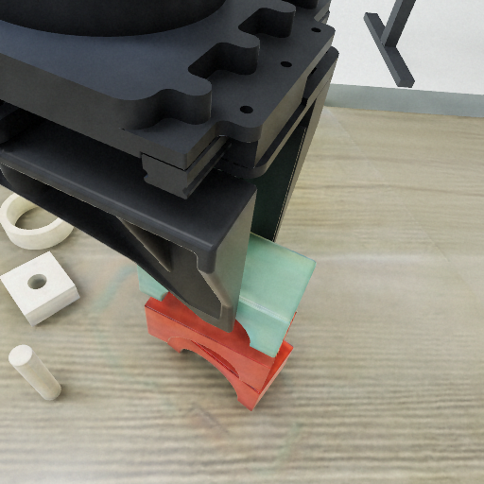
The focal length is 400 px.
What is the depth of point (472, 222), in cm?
30.8
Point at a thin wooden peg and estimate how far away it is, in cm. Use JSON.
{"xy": [43, 376], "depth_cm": 17.7}
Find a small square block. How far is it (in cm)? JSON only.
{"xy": [29, 292], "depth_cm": 21.4}
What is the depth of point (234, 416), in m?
0.203
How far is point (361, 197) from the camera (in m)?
0.310
